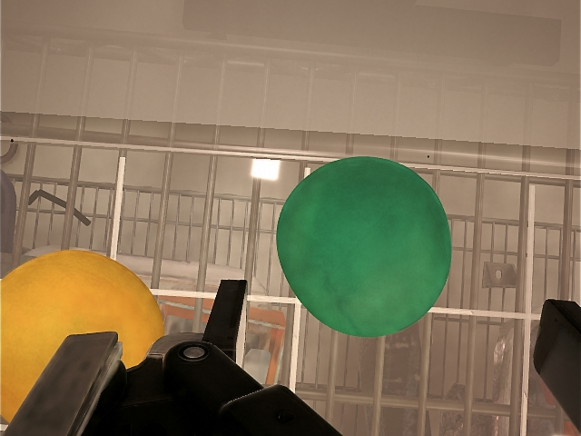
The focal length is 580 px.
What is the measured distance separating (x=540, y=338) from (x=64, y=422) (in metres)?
0.126

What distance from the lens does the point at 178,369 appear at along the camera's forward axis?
0.109 metres

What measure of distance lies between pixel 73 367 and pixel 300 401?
3.9cm

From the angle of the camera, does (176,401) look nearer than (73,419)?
No

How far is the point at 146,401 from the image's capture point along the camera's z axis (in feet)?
0.358

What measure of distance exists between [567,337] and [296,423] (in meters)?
0.087

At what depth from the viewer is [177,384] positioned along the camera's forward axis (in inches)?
4.27

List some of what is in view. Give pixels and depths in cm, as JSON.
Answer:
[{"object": "green ball", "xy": [370, 232], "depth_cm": 19.4}]

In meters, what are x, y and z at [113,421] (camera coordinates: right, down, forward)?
(-0.033, 0.037, 0.107)

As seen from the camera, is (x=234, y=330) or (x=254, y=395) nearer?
(x=254, y=395)

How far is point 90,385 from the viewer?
96mm

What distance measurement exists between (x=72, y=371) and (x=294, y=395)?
38 mm

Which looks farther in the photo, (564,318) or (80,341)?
(564,318)

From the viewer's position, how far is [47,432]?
8.4 centimetres

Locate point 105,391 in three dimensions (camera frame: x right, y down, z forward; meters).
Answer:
(-0.032, 0.030, 0.101)

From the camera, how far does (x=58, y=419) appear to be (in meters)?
0.087

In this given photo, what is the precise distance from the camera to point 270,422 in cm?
8.9

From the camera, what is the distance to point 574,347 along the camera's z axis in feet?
0.460
